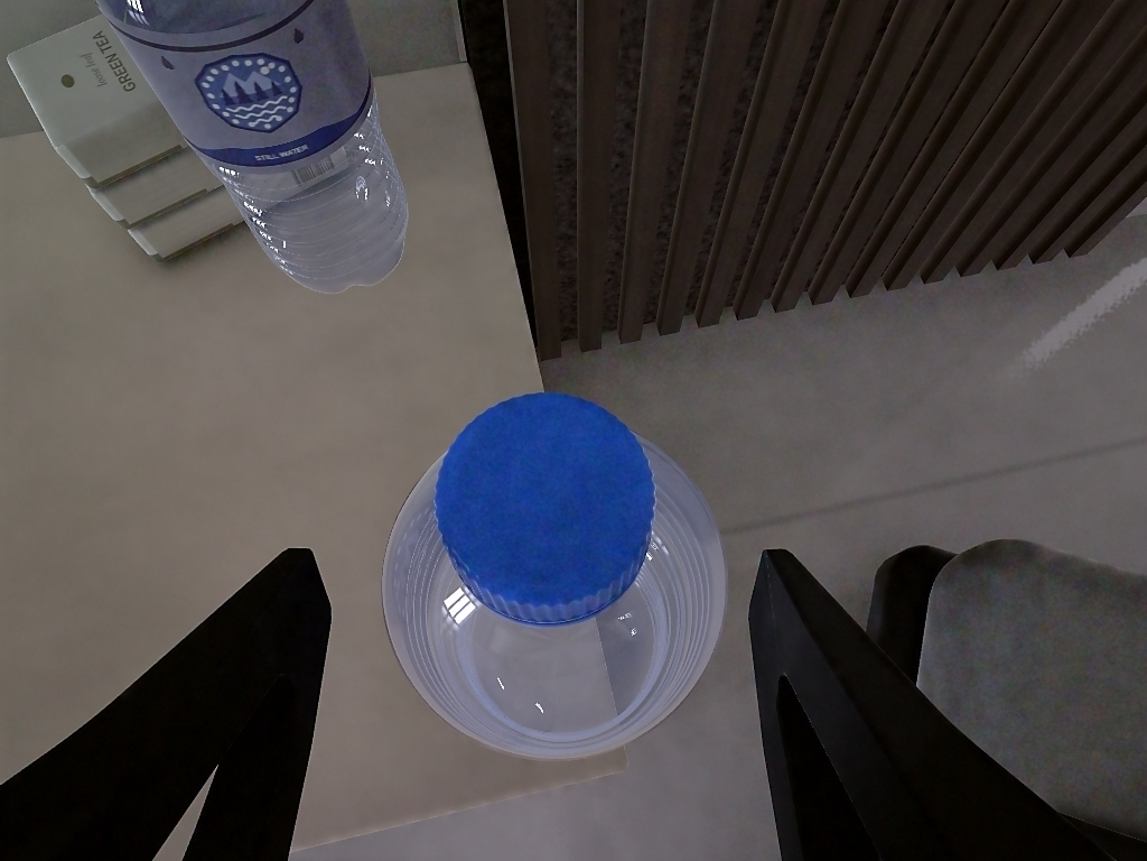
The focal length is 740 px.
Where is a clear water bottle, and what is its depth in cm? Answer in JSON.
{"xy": [304, 144], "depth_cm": 24.0}
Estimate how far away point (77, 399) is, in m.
0.312
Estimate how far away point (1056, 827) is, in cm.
5.2
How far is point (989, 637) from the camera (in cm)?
37.6
